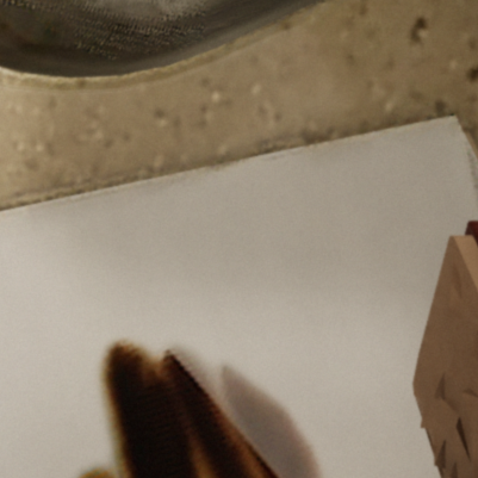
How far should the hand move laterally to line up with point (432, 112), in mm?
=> 71 millimetres to the right
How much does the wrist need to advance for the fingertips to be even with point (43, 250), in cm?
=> 8.6 centimetres
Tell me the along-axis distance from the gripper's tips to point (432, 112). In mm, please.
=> 101 millimetres
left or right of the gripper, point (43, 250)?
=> left
